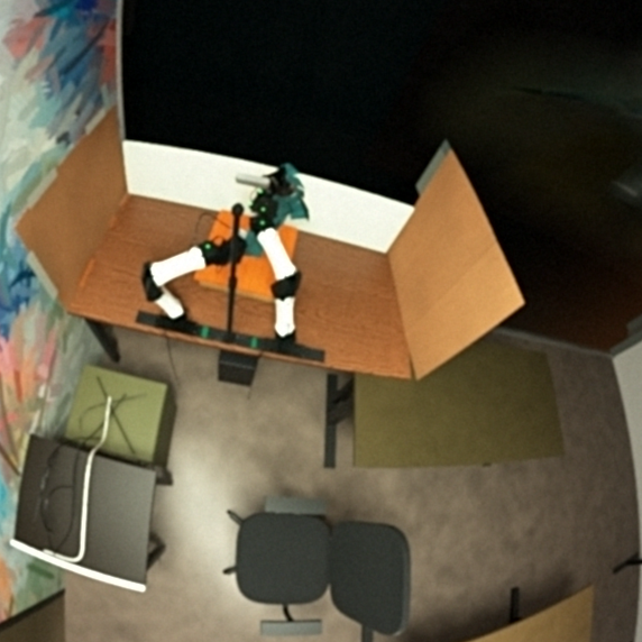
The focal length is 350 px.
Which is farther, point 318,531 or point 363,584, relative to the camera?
point 318,531

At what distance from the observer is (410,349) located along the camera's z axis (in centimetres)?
180.3

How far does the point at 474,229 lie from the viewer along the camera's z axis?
129.8cm

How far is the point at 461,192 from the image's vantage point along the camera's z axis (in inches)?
54.02

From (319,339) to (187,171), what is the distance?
1124 millimetres

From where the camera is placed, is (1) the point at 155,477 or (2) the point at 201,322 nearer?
(1) the point at 155,477

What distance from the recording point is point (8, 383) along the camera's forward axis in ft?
3.161

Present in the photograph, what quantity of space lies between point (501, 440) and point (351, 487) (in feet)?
3.235

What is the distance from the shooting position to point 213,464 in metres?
1.940

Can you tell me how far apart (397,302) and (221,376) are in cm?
115.3

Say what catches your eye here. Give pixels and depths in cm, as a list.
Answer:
- olive-green box (156,406): 154.3 cm

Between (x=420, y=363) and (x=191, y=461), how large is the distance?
145.0cm

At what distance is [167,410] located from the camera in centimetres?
169.6

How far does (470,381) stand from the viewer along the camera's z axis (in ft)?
6.050

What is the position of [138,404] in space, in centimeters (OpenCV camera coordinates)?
(-89.0, 41.2, 151.9)

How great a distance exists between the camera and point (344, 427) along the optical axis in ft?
7.490

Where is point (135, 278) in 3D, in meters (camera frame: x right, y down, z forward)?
(-0.919, -0.200, 1.554)
